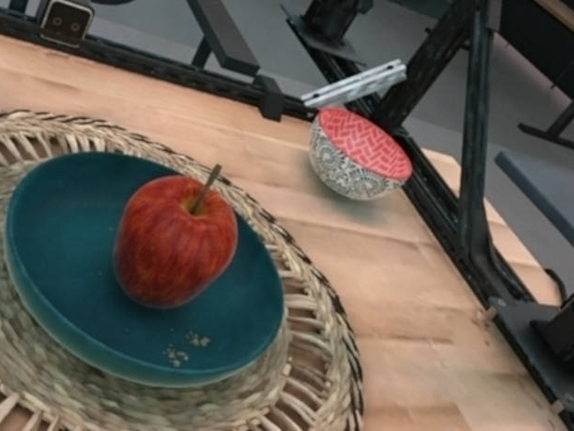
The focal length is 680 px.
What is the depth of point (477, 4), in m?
0.797
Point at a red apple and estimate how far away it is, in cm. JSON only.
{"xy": [165, 249], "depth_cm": 40.5}
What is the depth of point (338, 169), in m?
0.702
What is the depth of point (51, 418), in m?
0.365
